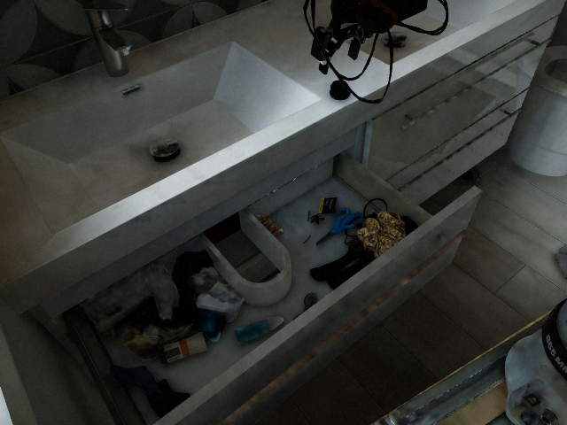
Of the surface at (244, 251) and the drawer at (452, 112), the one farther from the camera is the drawer at (452, 112).
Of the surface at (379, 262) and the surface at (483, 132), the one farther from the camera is the surface at (483, 132).
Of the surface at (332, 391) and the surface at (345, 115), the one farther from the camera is the surface at (332, 391).
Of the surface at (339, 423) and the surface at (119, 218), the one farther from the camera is the surface at (339, 423).
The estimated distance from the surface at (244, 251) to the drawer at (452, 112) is 26.3 in.
